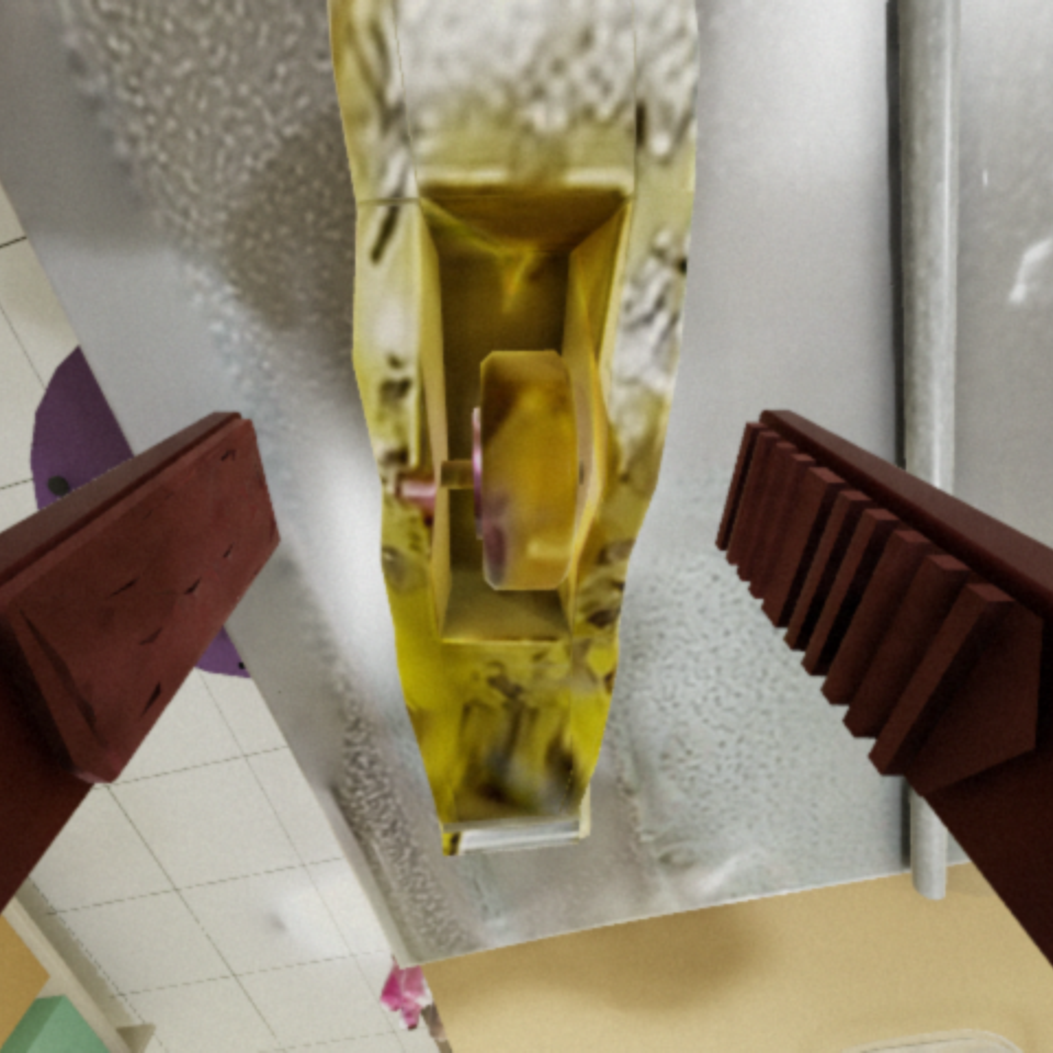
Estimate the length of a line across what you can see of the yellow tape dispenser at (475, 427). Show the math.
Physical size ≈ 5.0 cm
Endpoints: (369, 427), (666, 427)
Size in the image = 666 - 369 = 297 px
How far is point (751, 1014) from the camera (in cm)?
23.0
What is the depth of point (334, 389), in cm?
13.9
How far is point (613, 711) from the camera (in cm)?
17.2
